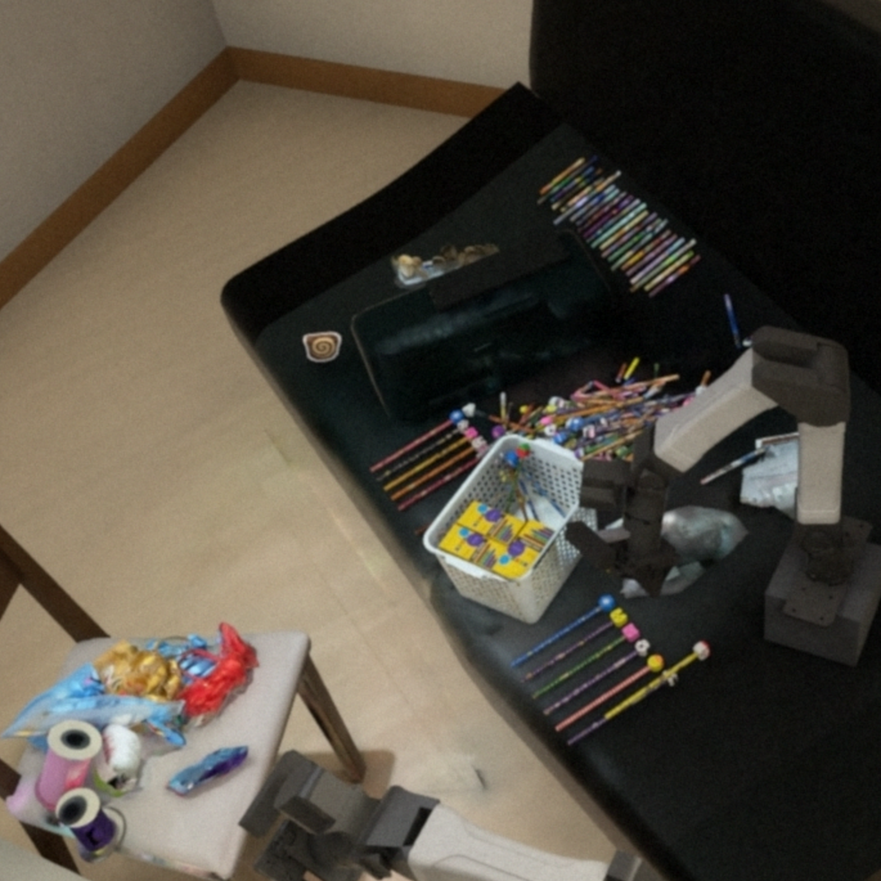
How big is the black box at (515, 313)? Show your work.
Actual size ≈ 45.4 cm
Edge pixels: (369, 373), (603, 277)
Size in the image = sqrt((603 - 369)^2 + (373 - 277)^2) = 253 px
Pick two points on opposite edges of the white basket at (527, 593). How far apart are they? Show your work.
Actual size ≈ 29.5 cm
Edge pixels: (466, 598), (569, 450)
Size in the image = sqrt((569 - 466)^2 + (598 - 450)^2) = 180 px
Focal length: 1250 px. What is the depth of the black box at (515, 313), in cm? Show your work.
Distance from the camera = focal length * actual size / size in the image = 1250 * 45.4 / 253 = 224.3 cm
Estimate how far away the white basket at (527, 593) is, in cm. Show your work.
Distance from the camera = focal length * actual size / size in the image = 1250 * 29.5 / 180 = 204.9 cm
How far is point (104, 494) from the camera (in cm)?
298.2
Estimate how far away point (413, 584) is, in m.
2.252
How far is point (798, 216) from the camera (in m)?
2.081
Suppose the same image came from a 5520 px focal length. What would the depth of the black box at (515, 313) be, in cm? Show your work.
Distance from the camera = focal length * actual size / size in the image = 5520 * 45.4 / 253 = 990.5 cm
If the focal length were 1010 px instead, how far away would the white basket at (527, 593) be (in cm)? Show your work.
Distance from the camera = focal length * actual size / size in the image = 1010 * 29.5 / 180 = 165.5 cm
